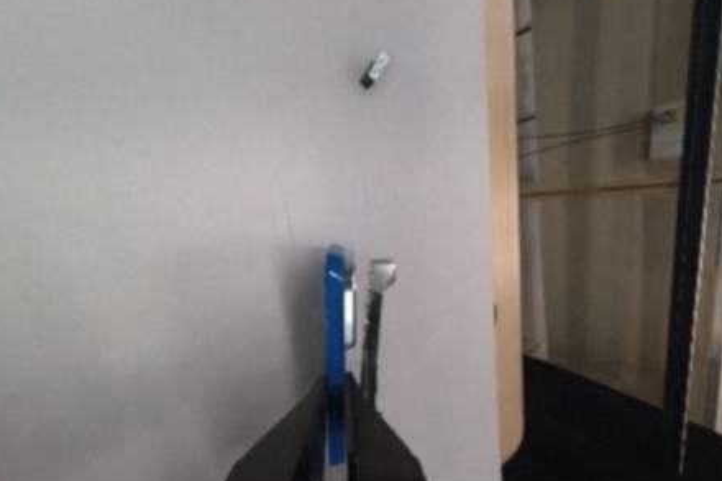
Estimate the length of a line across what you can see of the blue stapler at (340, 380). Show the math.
True size ≈ 13.3 cm
Edges: (340, 246), (340, 464)
Size in pixels = 464 - 246 = 218 px
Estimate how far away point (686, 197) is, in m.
0.600
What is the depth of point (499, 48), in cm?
31.3
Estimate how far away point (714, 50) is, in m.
0.528
